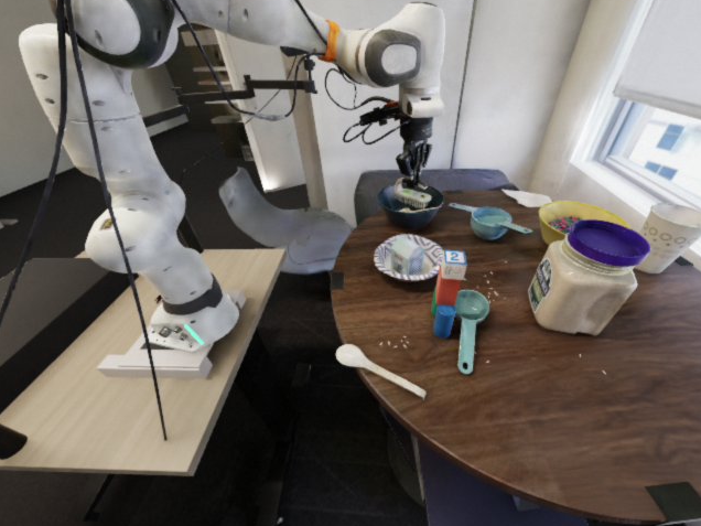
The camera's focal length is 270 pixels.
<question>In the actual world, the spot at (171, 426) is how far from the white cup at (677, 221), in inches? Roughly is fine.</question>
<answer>45</answer>
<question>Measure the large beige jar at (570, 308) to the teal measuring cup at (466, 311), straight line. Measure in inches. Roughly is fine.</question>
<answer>6</answer>
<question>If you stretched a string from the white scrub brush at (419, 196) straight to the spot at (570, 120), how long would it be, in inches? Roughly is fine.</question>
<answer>57</answer>
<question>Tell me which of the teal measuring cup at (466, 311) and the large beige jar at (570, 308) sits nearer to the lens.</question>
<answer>large beige jar</answer>
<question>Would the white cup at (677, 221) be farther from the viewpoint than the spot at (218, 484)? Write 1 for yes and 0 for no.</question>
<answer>0</answer>
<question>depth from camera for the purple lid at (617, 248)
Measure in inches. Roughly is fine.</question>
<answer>14</answer>
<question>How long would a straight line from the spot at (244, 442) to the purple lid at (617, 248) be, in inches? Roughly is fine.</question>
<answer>62</answer>
